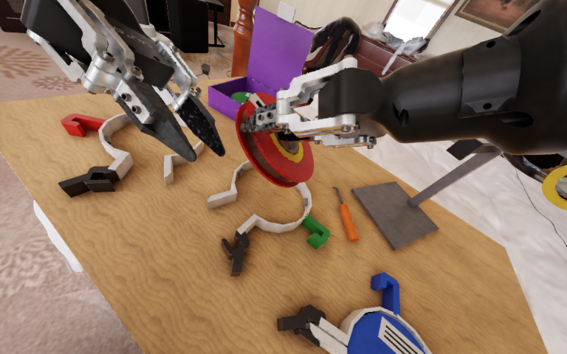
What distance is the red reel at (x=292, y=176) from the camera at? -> 196 mm
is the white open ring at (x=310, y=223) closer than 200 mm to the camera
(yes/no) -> No
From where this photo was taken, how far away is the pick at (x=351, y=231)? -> 327 mm
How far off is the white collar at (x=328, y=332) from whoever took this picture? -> 206 mm
